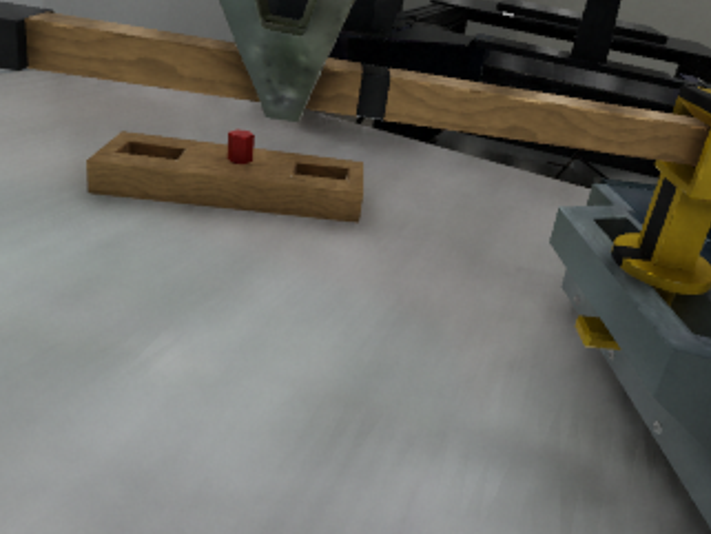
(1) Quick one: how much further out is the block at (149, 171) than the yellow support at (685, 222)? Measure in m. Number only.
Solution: 0.203
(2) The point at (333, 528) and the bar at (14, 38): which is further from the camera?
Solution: point at (333, 528)
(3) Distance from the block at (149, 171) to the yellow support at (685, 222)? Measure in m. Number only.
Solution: 0.347
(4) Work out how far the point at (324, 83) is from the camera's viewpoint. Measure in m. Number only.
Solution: 0.197
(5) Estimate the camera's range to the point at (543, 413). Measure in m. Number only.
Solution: 0.295
